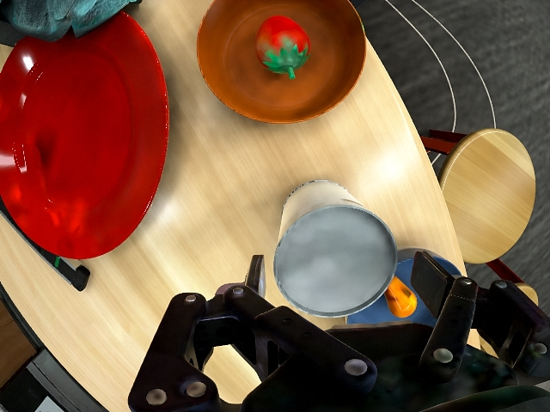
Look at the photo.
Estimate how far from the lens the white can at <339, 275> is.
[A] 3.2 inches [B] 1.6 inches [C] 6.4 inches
C
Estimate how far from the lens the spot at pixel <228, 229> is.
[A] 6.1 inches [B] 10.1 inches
B
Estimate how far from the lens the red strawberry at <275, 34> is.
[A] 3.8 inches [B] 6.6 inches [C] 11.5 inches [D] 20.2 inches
B
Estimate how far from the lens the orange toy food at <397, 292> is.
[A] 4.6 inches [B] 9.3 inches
B
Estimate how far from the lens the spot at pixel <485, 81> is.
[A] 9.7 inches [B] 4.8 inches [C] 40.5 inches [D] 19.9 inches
C
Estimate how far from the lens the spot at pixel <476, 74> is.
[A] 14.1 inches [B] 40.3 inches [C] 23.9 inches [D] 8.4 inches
B
